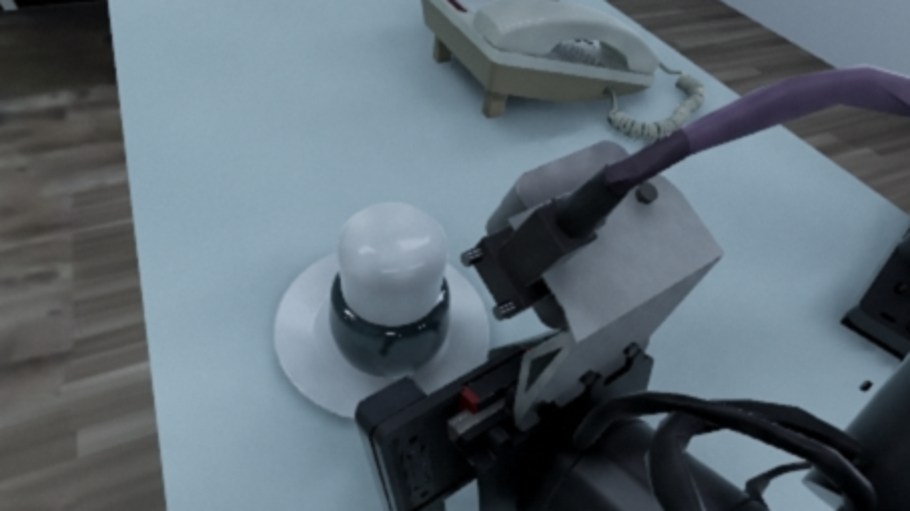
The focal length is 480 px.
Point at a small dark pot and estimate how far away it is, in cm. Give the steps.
Location: (409, 343)
Endpoints: (328, 325), (448, 327)
Size in the image = √((448 − 328)² + (327 − 325)²) = 120 px
Real size ≈ 6.7 cm
Depth = focal length × real size ÷ size in the image = 480 × 6.7 ÷ 120 = 26.8 cm
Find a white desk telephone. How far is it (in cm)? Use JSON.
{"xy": [456, 11], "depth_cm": 42.7}
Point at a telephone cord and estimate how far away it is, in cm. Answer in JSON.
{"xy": [668, 127], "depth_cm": 44.5}
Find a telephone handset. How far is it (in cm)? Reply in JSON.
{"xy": [534, 37], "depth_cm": 39.4}
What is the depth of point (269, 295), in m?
0.319
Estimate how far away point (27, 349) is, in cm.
111.8
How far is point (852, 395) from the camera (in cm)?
30.0
